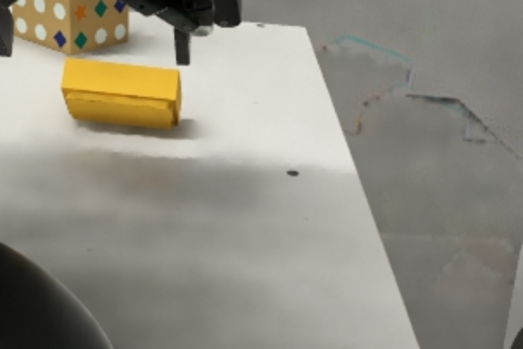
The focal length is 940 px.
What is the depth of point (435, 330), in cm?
163.5
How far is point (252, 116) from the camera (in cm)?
59.3
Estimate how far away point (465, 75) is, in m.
1.40
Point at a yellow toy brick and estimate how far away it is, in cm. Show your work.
Pixel: (90, 80)
Edges: (60, 87), (180, 100)
Span in the image = sqrt((180 - 60)^2 + (100 - 87)^2) = 121 px
True span: about 6.7 cm
Distance from the camera = focal length * true span / span in the image = 940 * 6.7 / 121 = 52.0 cm
